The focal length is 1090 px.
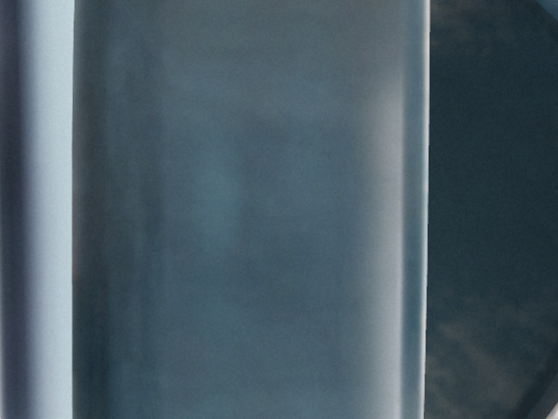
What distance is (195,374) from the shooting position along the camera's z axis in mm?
72

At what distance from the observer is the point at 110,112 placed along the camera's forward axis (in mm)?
71

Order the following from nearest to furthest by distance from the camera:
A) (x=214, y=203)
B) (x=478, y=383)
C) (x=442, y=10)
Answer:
(x=214, y=203), (x=478, y=383), (x=442, y=10)

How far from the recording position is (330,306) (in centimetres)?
7.2

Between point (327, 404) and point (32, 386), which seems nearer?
point (327, 404)

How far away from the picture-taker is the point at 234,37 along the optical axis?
7.2cm

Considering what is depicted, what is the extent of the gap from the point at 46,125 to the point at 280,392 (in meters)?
0.04

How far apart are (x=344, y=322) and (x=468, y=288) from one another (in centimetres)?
17.5

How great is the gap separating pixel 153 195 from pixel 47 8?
3.2 centimetres

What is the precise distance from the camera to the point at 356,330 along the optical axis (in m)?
0.07

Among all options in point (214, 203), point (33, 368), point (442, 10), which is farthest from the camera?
point (442, 10)

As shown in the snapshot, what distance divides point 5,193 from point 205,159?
33 millimetres

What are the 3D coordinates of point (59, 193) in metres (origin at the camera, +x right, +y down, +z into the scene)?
(-0.019, -0.001, 0.097)

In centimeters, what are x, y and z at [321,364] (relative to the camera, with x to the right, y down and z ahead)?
(0.3, 1.0, 7.2)

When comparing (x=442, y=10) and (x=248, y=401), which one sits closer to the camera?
(x=248, y=401)

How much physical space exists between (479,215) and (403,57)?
0.578ft

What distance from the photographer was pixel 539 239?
220mm

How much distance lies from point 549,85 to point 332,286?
0.517 feet

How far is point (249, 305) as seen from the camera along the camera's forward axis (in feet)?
0.23

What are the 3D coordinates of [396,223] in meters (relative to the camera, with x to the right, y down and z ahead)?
(0.008, 0.001, 0.072)

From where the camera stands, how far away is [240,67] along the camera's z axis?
2.83 inches

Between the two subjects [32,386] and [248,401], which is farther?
[32,386]

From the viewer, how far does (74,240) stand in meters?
0.07
